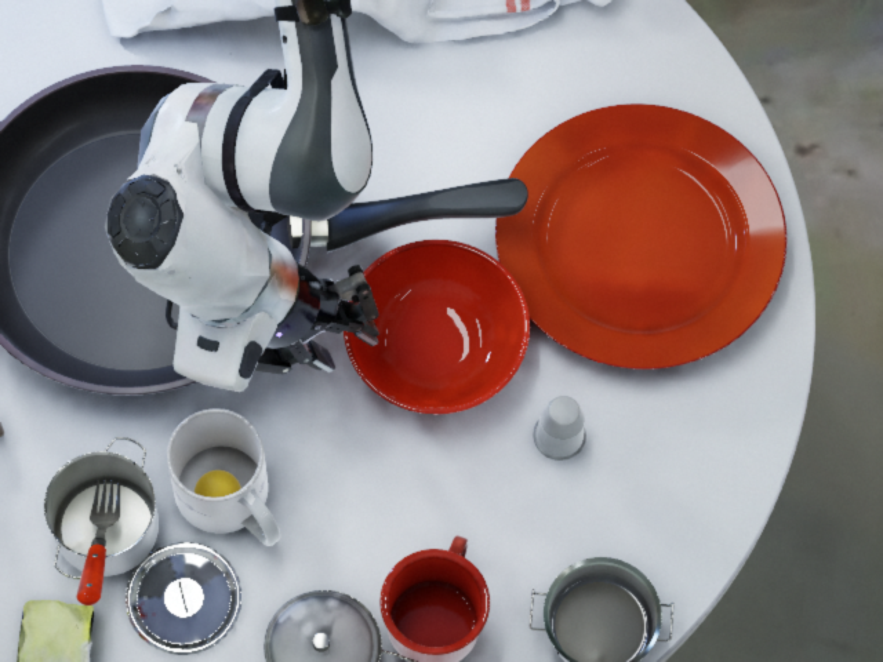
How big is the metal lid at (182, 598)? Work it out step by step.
Real size ~ 10.0 cm
Opposite edges: (125, 598), (242, 598)
Size in the image = 242 - 125 = 117 px
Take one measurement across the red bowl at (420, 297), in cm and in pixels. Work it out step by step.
Real size ~ 16.1 cm
Opposite edges: (412, 410), (466, 244)
Size in the image = sqrt((466 - 412)**2 + (410 - 244)**2) = 175 px
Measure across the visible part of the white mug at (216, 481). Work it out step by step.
Real size ~ 7.9 cm
Opposite edges: (173, 490), (266, 472)
Size in the image = sqrt((266 - 173)**2 + (490 - 472)**2) = 95 px
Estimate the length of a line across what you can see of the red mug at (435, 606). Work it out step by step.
Real size ~ 9.1 cm
Opposite edges: (386, 627), (487, 586)
Size in the image = sqrt((487 - 386)**2 + (627 - 586)**2) = 109 px
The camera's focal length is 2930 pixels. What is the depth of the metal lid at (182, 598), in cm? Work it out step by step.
Distance from the camera = focal length * real size / size in the image = 2930 * 10.0 / 117 = 250.4 cm
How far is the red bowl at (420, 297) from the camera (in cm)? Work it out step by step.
Distance from the camera = focal length * real size / size in the image = 2930 * 16.1 / 175 = 269.6 cm
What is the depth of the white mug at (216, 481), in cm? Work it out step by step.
Distance from the camera = focal length * real size / size in the image = 2930 * 7.9 / 95 = 243.7 cm
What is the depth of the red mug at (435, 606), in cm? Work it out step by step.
Distance from the camera = focal length * real size / size in the image = 2930 * 9.1 / 109 = 244.6 cm
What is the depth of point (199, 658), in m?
2.498
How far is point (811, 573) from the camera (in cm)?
329.7
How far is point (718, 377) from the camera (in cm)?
259.5
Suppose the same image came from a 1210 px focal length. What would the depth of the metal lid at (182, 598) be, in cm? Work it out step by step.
Distance from the camera = focal length * real size / size in the image = 1210 * 10.0 / 117 = 103.4 cm
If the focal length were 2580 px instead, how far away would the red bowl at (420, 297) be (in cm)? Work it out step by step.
Distance from the camera = focal length * real size / size in the image = 2580 * 16.1 / 175 = 237.4 cm
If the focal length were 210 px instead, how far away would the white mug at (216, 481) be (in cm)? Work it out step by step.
Distance from the camera = focal length * real size / size in the image = 210 * 7.9 / 95 = 17.5 cm
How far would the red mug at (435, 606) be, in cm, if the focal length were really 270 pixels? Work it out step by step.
Distance from the camera = focal length * real size / size in the image = 270 * 9.1 / 109 = 22.5 cm
